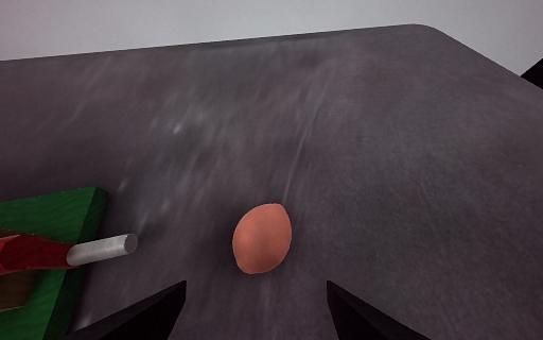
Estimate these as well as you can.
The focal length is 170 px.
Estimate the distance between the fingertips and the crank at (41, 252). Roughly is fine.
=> About 0.13 m
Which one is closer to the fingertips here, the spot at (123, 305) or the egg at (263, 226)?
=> The egg at (263, 226)
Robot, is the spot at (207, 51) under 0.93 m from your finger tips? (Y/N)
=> Y
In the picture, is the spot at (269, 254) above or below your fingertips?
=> Above
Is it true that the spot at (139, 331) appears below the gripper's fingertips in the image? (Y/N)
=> Y
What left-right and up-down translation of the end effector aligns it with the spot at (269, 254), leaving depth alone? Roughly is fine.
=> 0.01 m to the right; 0.01 m up
